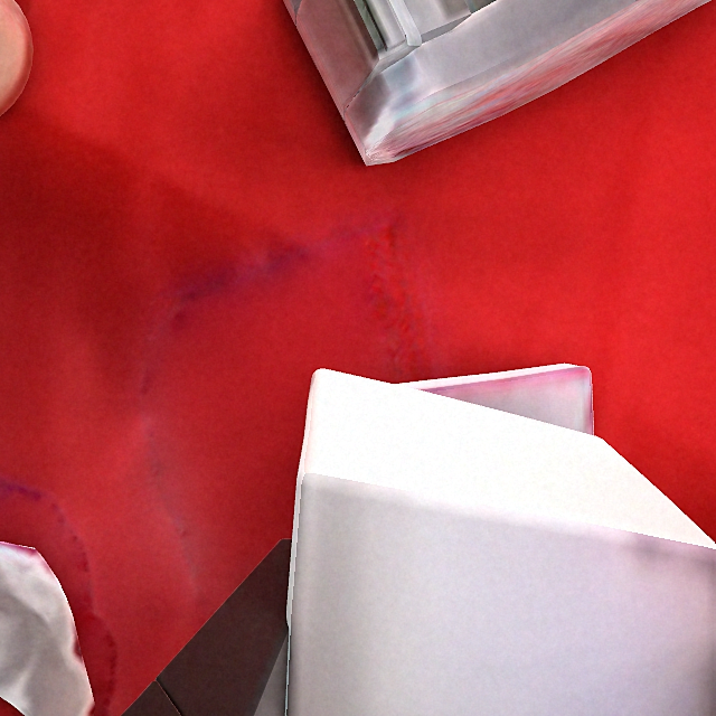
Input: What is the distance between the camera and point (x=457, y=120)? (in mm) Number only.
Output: 180
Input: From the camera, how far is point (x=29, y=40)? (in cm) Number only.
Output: 19.3
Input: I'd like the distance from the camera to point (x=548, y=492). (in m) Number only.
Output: 0.096
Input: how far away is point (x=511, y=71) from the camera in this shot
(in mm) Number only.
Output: 163
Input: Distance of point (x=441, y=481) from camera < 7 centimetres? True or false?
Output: false
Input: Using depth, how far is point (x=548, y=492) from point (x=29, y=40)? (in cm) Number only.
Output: 16.4
